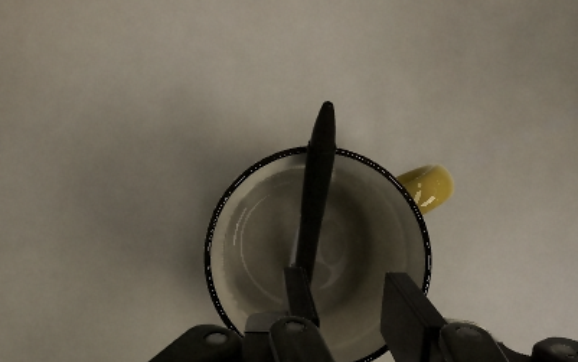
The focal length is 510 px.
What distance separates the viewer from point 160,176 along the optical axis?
11.71 inches

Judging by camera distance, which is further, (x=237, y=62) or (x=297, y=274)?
(x=237, y=62)

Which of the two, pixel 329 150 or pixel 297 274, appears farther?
pixel 329 150

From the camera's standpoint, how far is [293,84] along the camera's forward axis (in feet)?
1.011

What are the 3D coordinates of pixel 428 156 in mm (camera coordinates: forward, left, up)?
(314, -82, 15)

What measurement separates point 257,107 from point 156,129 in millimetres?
62

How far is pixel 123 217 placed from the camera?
0.294m

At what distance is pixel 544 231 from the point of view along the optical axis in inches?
12.53

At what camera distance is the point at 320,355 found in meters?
0.109

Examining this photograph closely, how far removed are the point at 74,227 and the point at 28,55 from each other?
10.8 cm

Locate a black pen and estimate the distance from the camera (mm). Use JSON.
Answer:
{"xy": [320, 156], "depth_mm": 206}

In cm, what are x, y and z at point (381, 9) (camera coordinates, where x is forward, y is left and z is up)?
(31.6, -5.5, 10.4)

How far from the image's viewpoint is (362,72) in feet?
1.025

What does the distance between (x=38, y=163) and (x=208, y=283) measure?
151mm

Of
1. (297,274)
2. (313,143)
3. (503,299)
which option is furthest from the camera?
(503,299)

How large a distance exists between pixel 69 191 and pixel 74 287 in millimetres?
57

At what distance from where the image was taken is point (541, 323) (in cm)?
31.5

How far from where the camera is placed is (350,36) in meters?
0.313
